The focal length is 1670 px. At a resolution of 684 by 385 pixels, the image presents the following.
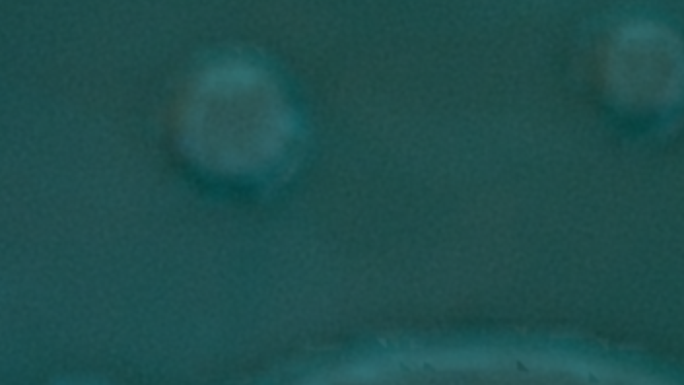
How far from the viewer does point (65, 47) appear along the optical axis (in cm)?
6.7

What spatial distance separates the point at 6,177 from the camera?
0.067 metres

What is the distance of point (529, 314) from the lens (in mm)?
65

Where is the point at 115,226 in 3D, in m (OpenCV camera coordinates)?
(-0.009, 0.001, 0.066)

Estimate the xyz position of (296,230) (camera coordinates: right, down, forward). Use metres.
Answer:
(-0.002, 0.001, 0.066)

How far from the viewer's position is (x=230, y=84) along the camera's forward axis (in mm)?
66

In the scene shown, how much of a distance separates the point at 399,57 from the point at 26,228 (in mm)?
16

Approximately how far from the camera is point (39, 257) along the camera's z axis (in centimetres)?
6.6

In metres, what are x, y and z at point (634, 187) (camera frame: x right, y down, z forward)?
(0.012, 0.000, 0.066)

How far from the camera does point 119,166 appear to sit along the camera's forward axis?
2.62 inches

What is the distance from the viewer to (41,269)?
66mm

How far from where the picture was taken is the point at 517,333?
0.212ft

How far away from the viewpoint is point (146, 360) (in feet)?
0.213
